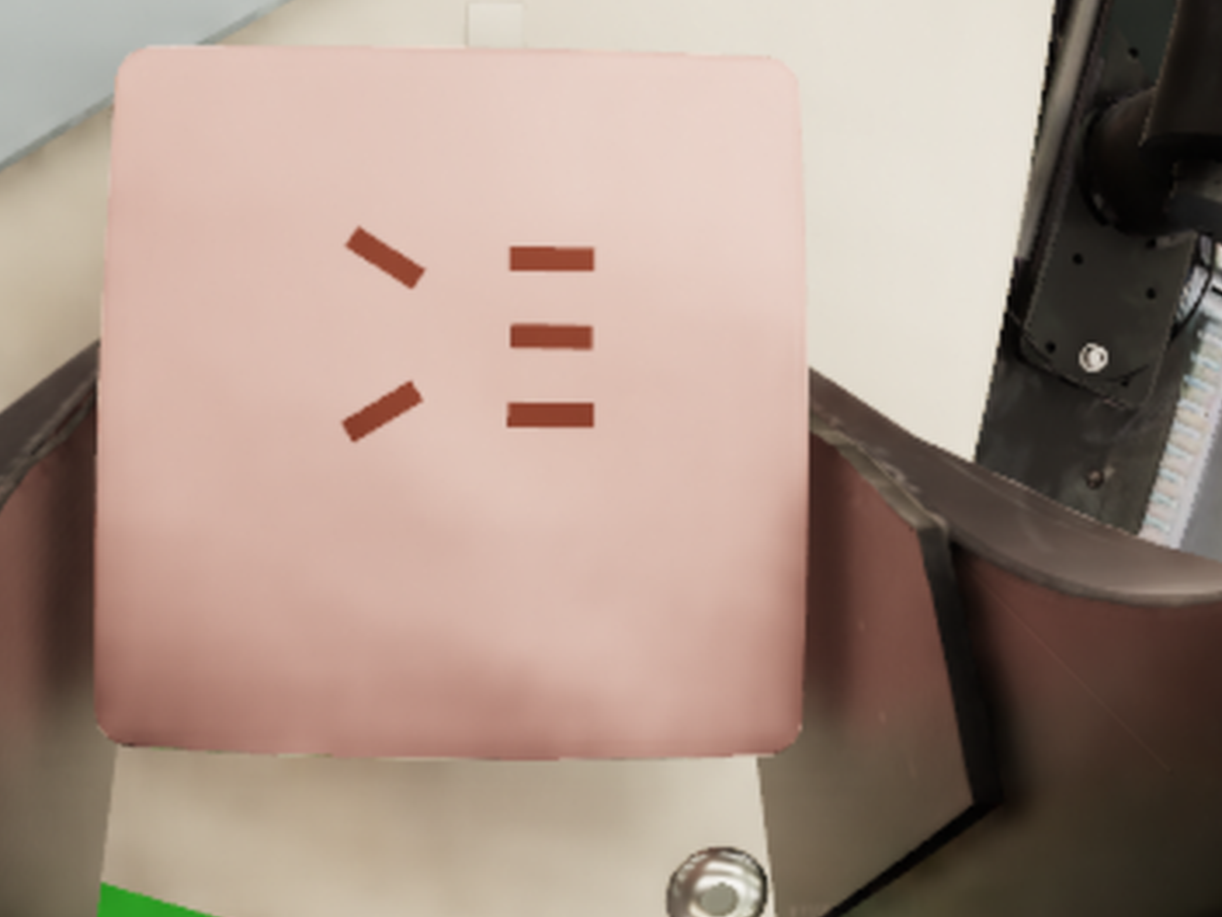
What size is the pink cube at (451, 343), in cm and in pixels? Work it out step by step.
True size: about 5.9 cm
Edges: (451, 45), (451, 759)
Apparent size = 759 - 45 = 714 px
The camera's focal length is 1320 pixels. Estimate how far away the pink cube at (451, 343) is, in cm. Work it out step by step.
Depth = focal length * true size / apparent size = 1320 * 5.9 / 714 = 10.9 cm
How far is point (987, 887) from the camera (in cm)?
7.5
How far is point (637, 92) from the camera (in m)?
0.108
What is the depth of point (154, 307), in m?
0.106
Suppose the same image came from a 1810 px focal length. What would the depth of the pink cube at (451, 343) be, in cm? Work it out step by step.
Depth = focal length * true size / apparent size = 1810 * 5.9 / 714 = 15.0 cm
